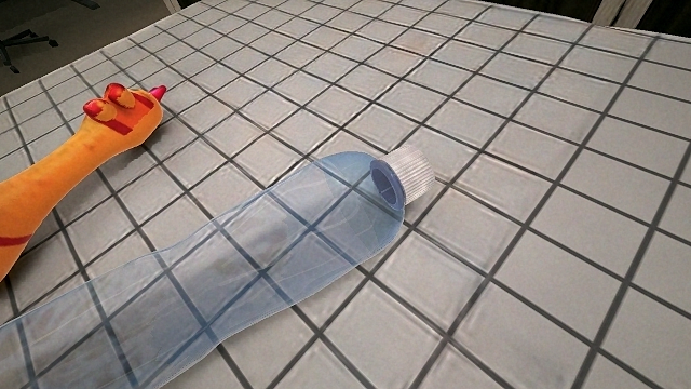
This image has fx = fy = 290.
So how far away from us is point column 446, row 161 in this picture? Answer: 19.7 cm
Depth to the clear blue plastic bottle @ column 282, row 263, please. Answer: 11.6 cm
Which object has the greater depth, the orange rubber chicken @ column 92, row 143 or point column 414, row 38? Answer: Point column 414, row 38
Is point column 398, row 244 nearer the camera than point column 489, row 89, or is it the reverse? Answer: Point column 398, row 244
